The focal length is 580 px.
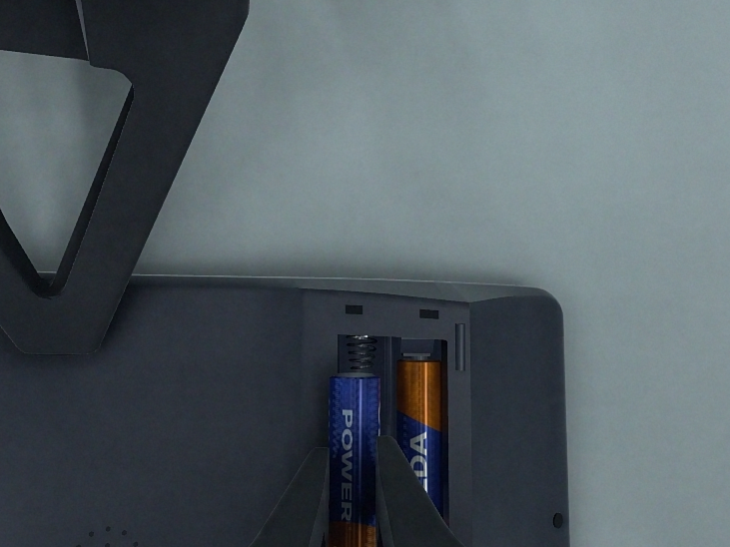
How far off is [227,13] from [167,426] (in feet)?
0.274

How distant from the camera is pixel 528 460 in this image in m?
0.141

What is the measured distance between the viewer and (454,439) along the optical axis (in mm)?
124

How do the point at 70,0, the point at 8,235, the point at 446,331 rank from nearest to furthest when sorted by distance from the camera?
the point at 70,0
the point at 8,235
the point at 446,331

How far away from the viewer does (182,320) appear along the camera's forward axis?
0.125 m

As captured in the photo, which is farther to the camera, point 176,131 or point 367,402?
point 367,402

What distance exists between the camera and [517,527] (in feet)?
0.446

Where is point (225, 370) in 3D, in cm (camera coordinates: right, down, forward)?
(-3.0, 2.1, 12.5)

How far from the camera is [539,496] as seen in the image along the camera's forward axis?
0.142 metres

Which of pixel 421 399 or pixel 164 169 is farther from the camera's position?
pixel 421 399

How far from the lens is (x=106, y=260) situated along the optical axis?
107mm

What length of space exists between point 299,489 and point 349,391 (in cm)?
2.5

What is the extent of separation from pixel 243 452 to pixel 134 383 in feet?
0.089

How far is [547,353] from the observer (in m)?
0.148

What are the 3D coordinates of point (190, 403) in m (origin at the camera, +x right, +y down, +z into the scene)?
(-0.037, 0.028, 0.124)

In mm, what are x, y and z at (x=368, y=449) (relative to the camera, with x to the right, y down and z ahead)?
(1, 34, 112)

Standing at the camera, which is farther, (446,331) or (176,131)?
(446,331)

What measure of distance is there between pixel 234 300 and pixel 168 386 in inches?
0.89

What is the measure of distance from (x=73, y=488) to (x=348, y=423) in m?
0.059

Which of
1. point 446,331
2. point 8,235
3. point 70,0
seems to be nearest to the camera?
point 70,0

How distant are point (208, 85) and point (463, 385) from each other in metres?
0.079

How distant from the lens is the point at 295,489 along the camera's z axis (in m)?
0.092

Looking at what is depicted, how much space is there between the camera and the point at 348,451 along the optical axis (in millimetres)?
111
